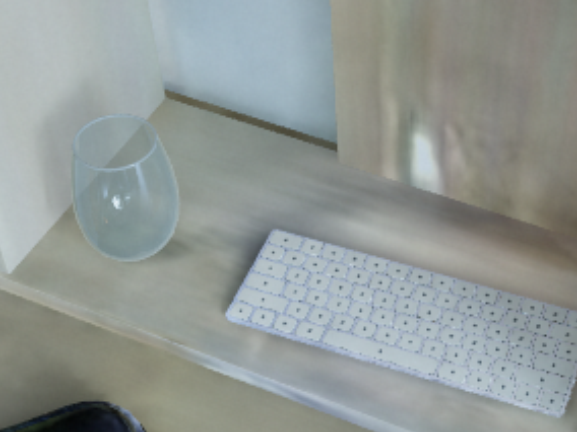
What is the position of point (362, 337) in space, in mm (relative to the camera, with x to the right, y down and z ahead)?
(58, 95, 965)

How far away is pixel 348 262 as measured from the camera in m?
1.013

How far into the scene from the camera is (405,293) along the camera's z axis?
988mm

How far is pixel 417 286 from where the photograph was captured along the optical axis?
3.253ft

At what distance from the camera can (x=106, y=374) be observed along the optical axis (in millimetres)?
990

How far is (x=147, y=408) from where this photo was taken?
3.162 feet

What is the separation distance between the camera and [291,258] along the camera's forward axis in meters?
1.022

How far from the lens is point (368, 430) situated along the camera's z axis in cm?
93.4

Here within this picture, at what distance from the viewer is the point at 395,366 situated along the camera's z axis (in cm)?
94.5

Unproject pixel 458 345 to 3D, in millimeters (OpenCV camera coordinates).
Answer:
(131, 101, 951)
